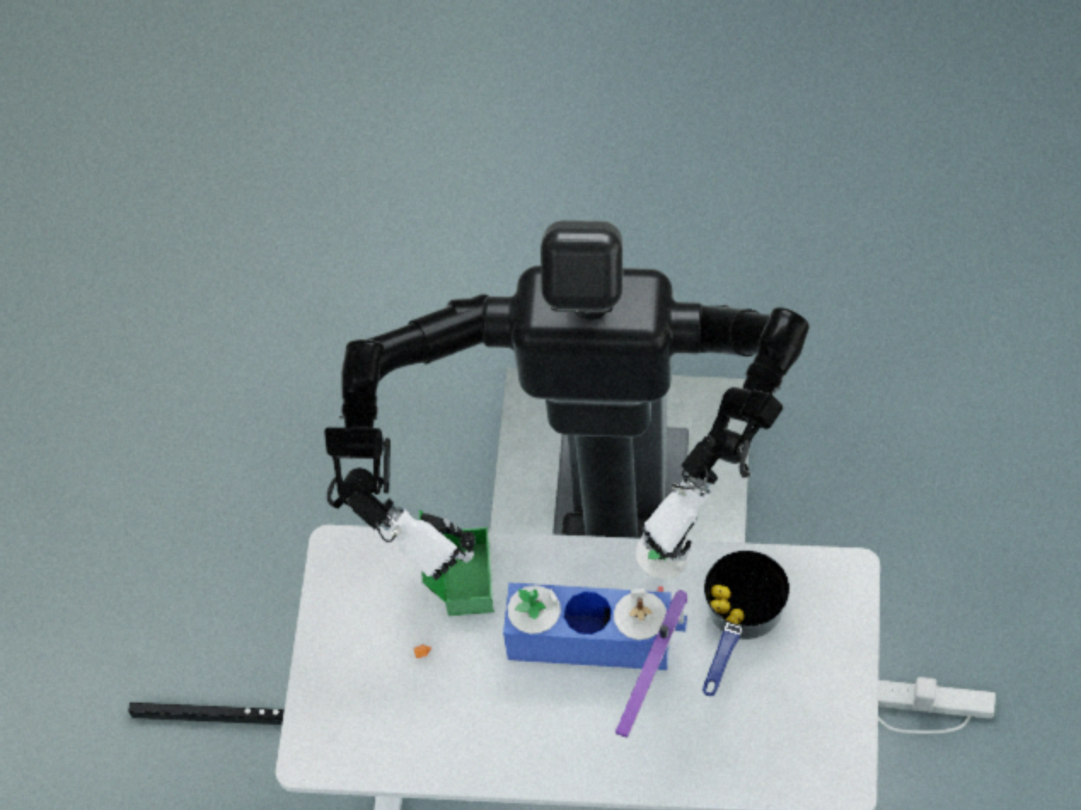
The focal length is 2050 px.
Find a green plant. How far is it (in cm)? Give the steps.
Location: (544, 606)
Edges: (508, 614), (559, 604)
Size in pixels = √((559 − 508)² + (614 − 604)²) = 52 px
Physical size ≈ 10.4 cm
Distance from the camera = focal length × physical size / size in pixels = 2050 × 10.4 / 52 = 410.0 cm
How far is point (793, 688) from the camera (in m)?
4.165
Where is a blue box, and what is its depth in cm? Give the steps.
Location: (597, 643)
Edges: (506, 657), (668, 663)
Size in pixels = √((668 − 506)² + (663 − 657)²) = 162 px
Physical size ≈ 33.0 cm
Distance from the camera = focal length × physical size / size in pixels = 2050 × 33.0 / 162 = 417.6 cm
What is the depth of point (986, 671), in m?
4.988
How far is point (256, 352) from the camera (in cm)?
538.5
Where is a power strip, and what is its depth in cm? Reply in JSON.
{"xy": [902, 691], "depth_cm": 492.3}
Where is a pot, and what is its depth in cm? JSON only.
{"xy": [766, 577], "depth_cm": 426.0}
